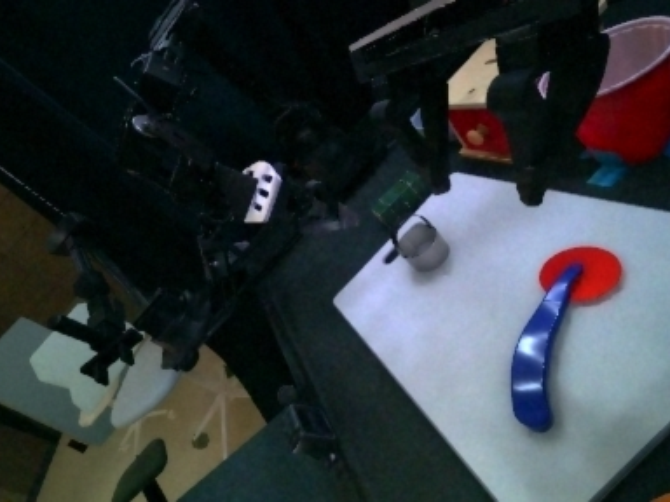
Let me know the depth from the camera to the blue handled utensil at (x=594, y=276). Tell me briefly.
I'd say 329 millimetres.

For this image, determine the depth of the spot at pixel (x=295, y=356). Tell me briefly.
Depth: 542 millimetres.

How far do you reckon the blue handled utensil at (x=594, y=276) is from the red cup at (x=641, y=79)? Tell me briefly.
roughly 166 millimetres

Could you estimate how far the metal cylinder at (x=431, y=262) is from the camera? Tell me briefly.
452 millimetres, roughly.

